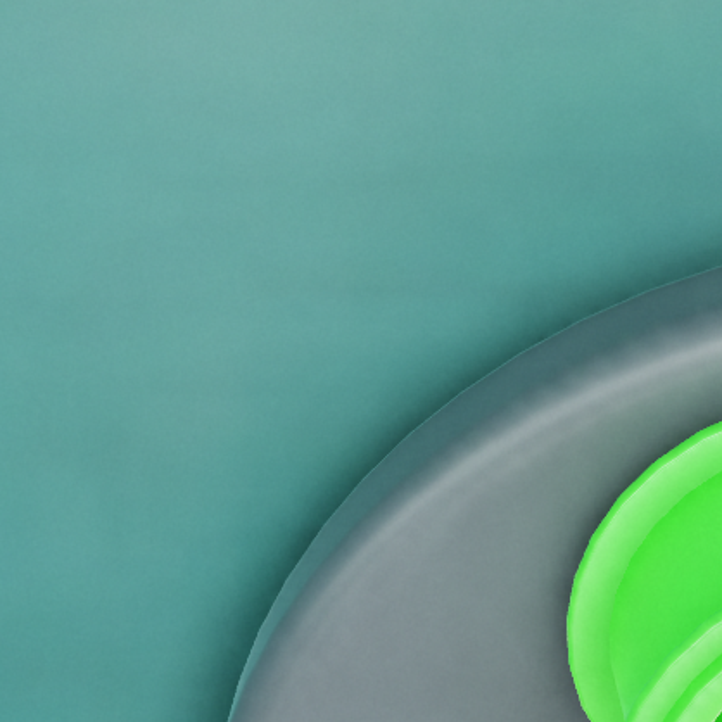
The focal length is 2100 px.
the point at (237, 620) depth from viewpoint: 159mm
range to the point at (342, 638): 144mm
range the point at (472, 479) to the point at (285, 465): 19mm
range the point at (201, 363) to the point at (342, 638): 22mm
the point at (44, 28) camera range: 135mm
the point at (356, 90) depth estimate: 138mm
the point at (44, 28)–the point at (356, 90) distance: 21mm
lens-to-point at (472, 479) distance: 138mm
